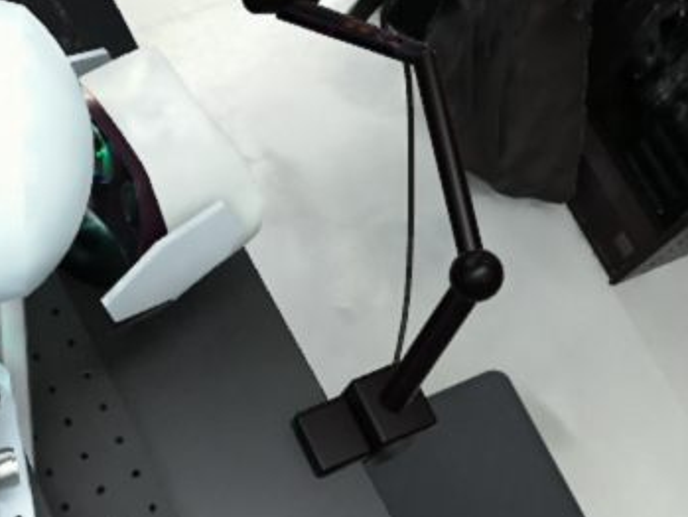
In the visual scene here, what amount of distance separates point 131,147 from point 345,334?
976mm

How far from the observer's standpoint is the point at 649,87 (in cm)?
152.9

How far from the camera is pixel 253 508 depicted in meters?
0.696

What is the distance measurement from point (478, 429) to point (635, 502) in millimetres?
547

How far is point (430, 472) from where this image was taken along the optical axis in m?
1.078

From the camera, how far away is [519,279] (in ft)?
5.436

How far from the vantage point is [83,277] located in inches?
28.54

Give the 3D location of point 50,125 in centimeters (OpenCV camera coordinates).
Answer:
(-8.6, -3.9, 30.5)

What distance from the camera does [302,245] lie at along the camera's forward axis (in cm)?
158.9

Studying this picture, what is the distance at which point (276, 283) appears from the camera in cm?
155.3

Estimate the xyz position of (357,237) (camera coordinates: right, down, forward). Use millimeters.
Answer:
(19, -30, 1618)

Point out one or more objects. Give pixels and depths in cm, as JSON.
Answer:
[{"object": "tote bag", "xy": [531, 101], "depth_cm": 152.0}]

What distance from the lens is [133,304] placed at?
579 mm
